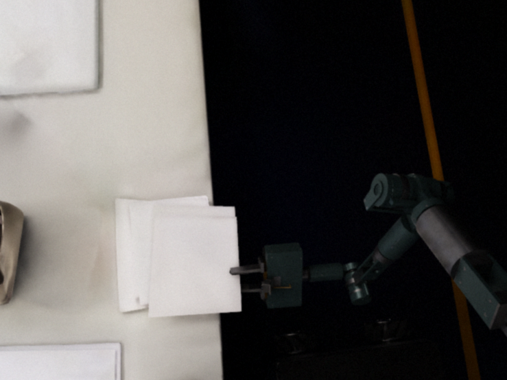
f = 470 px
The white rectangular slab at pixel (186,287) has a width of 21.0 cm.
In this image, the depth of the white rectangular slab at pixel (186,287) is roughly 112.0 cm.
